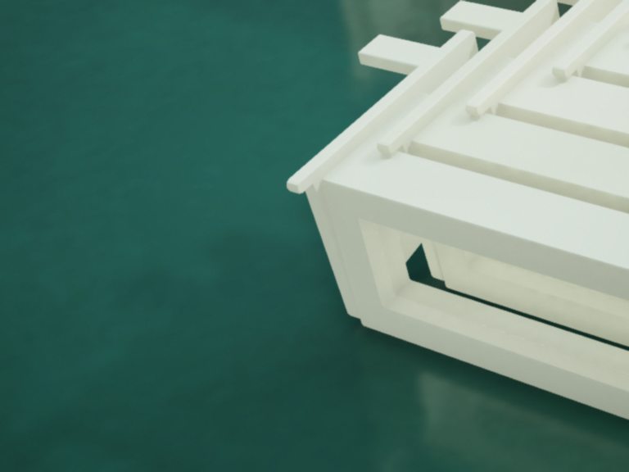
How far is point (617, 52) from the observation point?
46.6 cm

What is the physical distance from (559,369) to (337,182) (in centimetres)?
7.1

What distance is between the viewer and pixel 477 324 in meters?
0.45

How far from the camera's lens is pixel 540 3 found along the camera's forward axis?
0.49 meters

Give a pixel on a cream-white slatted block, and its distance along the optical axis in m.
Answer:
(471, 215), 0.425 m

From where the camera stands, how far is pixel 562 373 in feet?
1.42

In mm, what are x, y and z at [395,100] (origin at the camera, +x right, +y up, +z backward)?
(21, 35, -467)

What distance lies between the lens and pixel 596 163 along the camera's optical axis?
430 mm

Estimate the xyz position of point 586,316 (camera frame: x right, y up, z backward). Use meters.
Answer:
(0.068, -0.020, -0.451)

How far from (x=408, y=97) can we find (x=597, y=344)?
0.08 m

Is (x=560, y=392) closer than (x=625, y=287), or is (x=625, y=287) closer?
(x=625, y=287)

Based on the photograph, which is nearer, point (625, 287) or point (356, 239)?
point (625, 287)

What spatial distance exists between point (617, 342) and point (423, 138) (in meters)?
0.07

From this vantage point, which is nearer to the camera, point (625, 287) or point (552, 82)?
point (625, 287)

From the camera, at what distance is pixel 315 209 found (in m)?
0.46

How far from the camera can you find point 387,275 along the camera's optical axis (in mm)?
467

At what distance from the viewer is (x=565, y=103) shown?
0.45 m

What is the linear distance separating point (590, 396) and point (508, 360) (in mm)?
24
